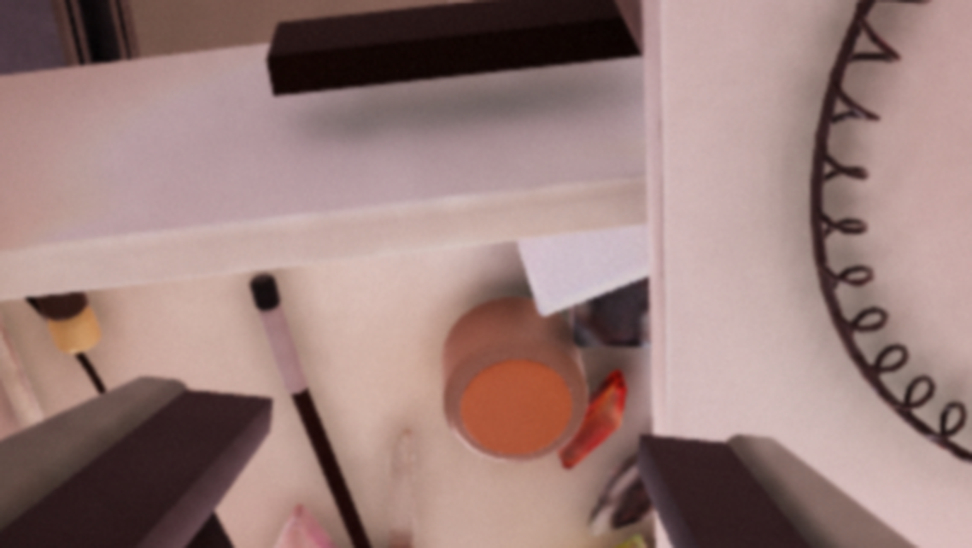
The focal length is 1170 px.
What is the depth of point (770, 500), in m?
0.084
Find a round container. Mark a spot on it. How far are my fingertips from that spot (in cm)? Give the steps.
Where the fingertips would meet: pixel (444, 534), depth ≈ 10.3 cm
Round container: pixel (493, 341), depth ≈ 33.1 cm
Forward = object depth − fingertip depth = 33.1 − 10.3 = 22.8 cm
Right of the fingertips ≈ 0.8 cm
Down from the fingertips ≈ -2.5 cm
Straight-line distance = √(forward² + right² + down²) = √(22.8² + 0.8² + (-2.5)²) = 23.0 cm
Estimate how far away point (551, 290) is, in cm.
32.3
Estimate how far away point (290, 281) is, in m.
0.347
